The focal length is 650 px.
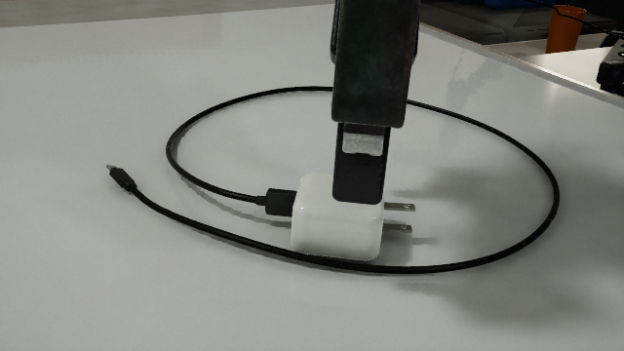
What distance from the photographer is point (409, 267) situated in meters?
0.32

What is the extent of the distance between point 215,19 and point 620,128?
45.4 cm

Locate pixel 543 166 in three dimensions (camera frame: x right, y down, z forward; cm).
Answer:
(15.5, -0.6, 43.6)

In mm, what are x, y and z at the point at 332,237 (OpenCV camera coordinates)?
(10, 30, 319)

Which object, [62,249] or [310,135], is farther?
[310,135]

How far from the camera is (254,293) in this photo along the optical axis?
298 millimetres

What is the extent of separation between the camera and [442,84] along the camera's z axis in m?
0.59

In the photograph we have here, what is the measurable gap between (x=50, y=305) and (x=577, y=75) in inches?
26.36

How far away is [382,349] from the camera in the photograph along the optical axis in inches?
10.60

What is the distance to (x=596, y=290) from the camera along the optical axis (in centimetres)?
31.7

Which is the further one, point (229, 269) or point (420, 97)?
point (420, 97)

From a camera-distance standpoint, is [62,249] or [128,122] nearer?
[62,249]

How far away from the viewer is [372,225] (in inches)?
12.36

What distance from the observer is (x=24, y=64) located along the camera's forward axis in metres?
0.57

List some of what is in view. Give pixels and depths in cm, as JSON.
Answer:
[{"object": "white charger", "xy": [332, 217], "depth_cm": 31.4}, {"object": "black cable", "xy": [382, 269], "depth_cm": 31.5}]

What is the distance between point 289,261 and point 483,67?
0.40 metres

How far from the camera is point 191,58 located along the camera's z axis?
617mm

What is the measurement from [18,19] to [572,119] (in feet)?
1.93
